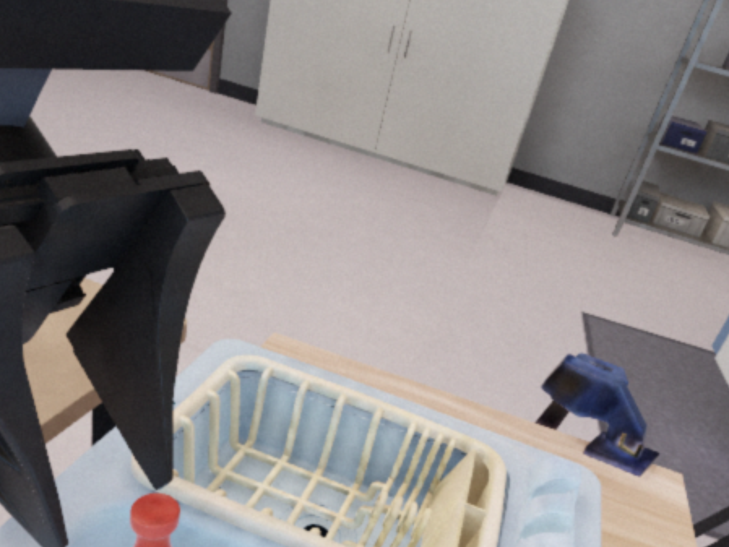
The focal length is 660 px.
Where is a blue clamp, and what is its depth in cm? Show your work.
Pixel: (609, 398)
Opposite edges: (548, 376), (645, 438)
Size in pixels = sqrt((645 - 548)**2 + (438 - 376)**2) = 115 px
Real size ~ 9.6 cm
Depth = focal length * real size / size in pixels = 660 * 9.6 / 115 = 55.1 cm
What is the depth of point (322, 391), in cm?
41.5
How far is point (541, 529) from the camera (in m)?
0.34
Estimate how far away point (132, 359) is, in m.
0.26
